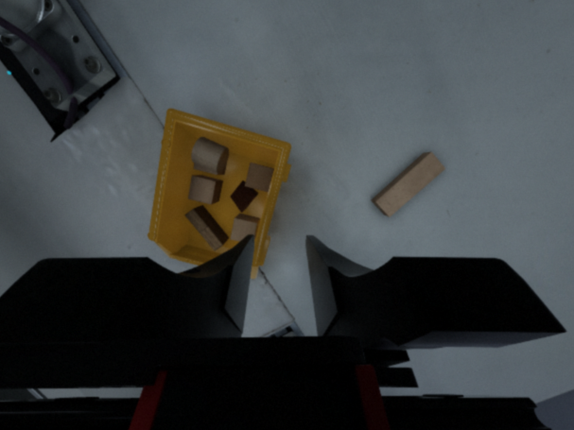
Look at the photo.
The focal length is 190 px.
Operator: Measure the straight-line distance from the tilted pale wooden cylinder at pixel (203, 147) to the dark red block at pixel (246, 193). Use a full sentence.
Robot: Taking depth into account, the tilted pale wooden cylinder at pixel (203, 147) and the dark red block at pixel (246, 193) are 75 millimeters apart.
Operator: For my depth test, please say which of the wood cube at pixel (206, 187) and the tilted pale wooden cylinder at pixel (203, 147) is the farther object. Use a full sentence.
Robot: Between the wood cube at pixel (206, 187) and the tilted pale wooden cylinder at pixel (203, 147), the object deeper in the scene is the wood cube.
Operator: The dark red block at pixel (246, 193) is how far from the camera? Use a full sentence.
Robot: From where the picture was taken, the dark red block at pixel (246, 193) is about 245 millimeters away.
